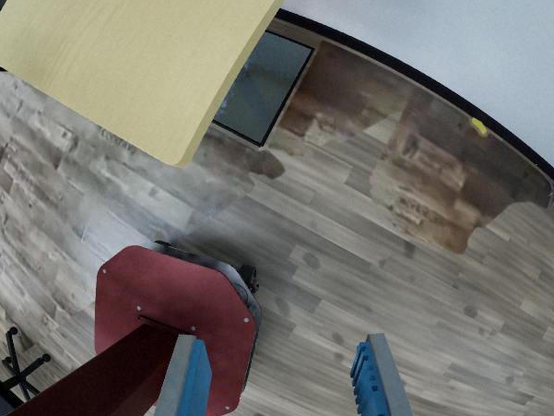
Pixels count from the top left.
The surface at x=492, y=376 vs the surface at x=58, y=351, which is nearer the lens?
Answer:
the surface at x=492, y=376
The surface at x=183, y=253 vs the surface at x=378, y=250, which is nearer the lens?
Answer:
the surface at x=183, y=253
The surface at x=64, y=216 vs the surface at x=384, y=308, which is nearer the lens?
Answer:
the surface at x=384, y=308
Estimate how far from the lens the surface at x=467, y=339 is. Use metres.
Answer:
roughly 0.972 meters
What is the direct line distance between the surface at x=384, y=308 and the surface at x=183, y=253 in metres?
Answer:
roughly 0.716 meters
